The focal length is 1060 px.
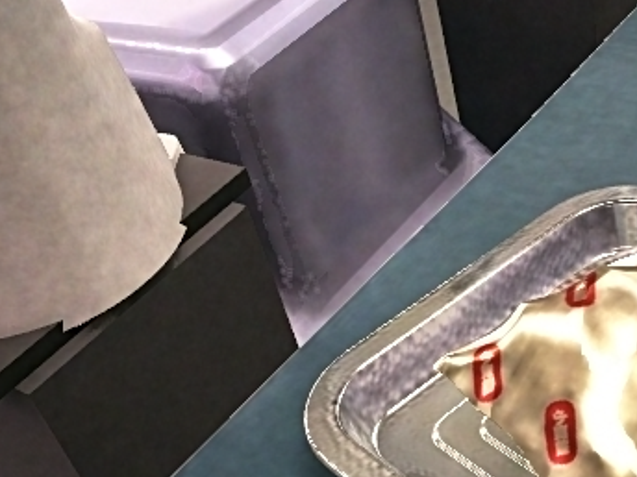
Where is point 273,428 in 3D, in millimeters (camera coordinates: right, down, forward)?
(-17, 70, 393)

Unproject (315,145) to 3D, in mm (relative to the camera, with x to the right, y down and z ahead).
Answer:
(-1, -57, 667)

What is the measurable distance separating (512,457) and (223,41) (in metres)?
0.347

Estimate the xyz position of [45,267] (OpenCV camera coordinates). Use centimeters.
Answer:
(-11.2, 1.3, 46.2)

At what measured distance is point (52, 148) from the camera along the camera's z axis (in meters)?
0.453

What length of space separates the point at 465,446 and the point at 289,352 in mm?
228

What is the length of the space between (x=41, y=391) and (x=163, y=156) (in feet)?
0.455

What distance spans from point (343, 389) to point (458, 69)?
0.560 meters

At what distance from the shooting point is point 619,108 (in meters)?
0.514

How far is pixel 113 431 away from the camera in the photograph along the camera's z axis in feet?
1.605

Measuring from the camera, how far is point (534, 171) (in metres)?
0.488

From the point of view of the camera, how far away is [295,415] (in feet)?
1.299

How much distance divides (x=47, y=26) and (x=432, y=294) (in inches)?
7.41

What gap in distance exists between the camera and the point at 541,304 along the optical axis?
283mm

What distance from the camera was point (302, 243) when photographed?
2.217 ft

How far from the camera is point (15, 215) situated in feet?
1.483

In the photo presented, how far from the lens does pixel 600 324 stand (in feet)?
0.895
